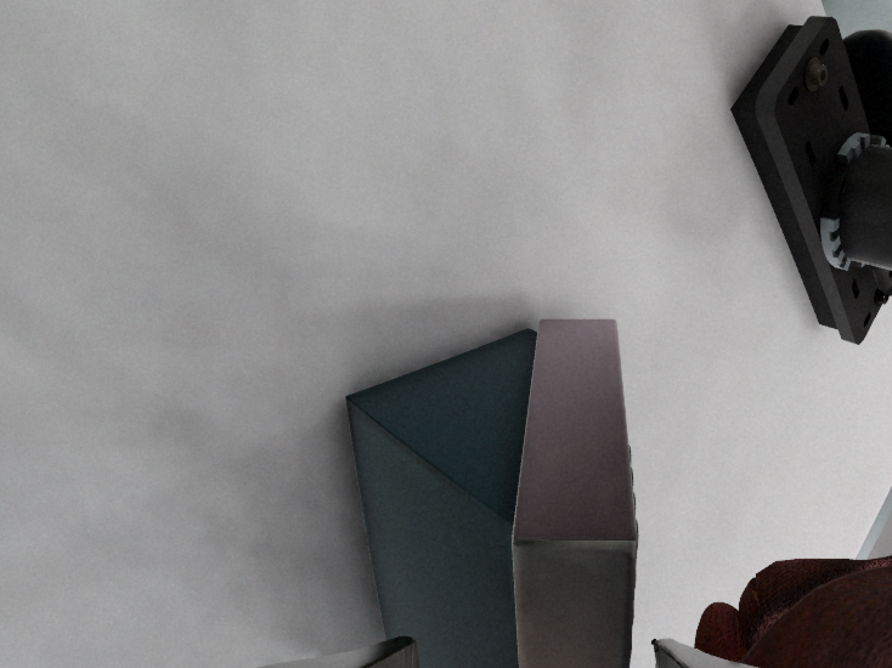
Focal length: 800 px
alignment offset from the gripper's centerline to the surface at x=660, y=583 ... 6.0 centimetres right, then 8.2 centimetres down
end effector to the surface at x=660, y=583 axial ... 23.0 centimetres
